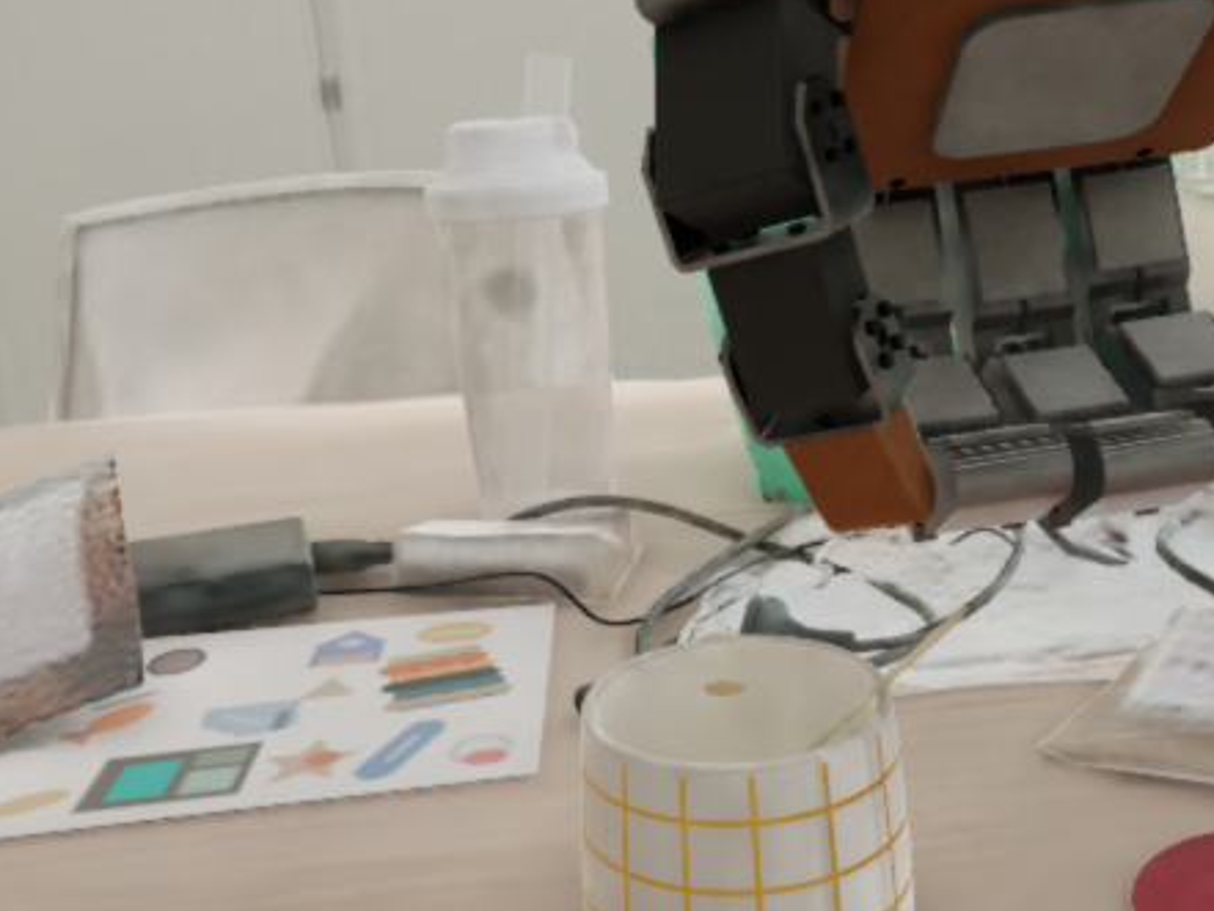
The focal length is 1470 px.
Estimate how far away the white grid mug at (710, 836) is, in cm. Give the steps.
Physical size ~ 8.5 cm
Edges: (580, 836), (910, 836)
Size in the image = 910 - 580 = 330 px
Distance = focal length * physical size / size in the image = 1470 * 8.5 / 330 = 37.9 cm
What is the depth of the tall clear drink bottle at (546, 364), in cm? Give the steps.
Physical size ~ 7.7 cm
Edges: (459, 372), (610, 359)
Size in the image = sqrt((610 - 459)**2 + (372 - 359)**2) = 152 px
Distance = focal length * physical size / size in the image = 1470 * 7.7 / 152 = 74.5 cm
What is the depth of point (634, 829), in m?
0.358
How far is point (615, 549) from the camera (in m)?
0.680
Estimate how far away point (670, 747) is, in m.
0.426
